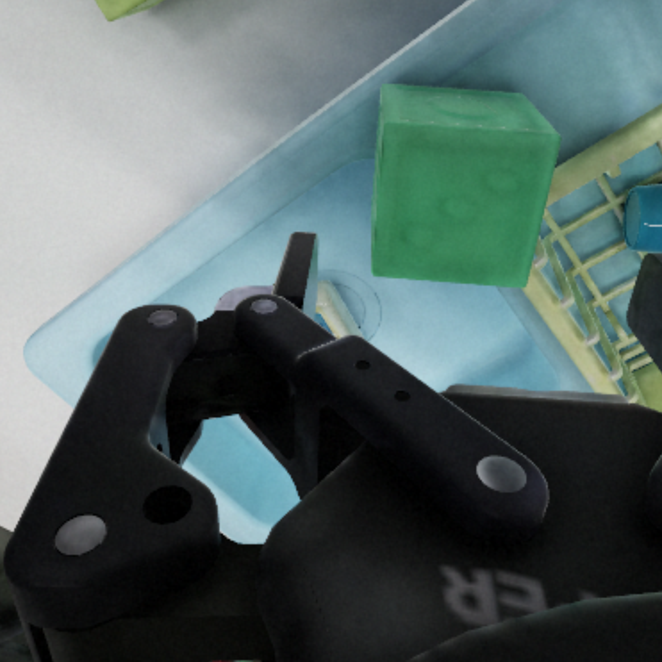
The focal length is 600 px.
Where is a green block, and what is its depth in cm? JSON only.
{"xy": [452, 165], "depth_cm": 18.9}
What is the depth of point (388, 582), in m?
0.068
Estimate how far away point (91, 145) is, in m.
0.352
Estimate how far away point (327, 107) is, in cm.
24.2
